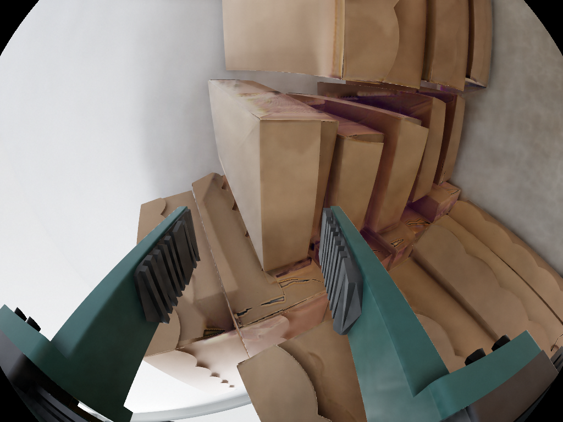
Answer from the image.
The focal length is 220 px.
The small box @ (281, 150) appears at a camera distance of 9.8 cm.
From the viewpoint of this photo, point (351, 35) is 6.8 cm away.
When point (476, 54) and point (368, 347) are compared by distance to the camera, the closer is point (368, 347).
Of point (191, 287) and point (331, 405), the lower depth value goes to point (331, 405).
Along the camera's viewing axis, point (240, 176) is 14.3 cm out.
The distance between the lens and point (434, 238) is 14.6 cm.
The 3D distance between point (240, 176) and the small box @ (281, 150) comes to 5.3 cm.
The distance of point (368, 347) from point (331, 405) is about 7.0 cm.
